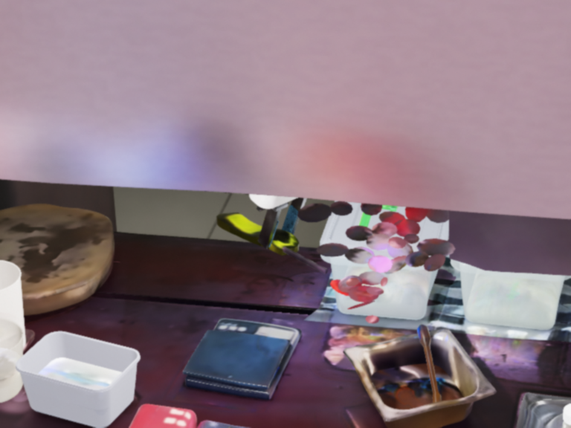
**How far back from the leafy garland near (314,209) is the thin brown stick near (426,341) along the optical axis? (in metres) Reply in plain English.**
The front-to-back separation from the leafy garland near (314,209) back to the thin brown stick near (426,341) is 0.44 m.

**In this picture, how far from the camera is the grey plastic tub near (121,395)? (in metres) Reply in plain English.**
From the viewpoint of this photo, the grey plastic tub near (121,395) is 2.33 m away.

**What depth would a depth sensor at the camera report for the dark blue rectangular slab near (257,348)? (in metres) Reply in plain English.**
The camera is separated from the dark blue rectangular slab near (257,348) by 2.45 m.

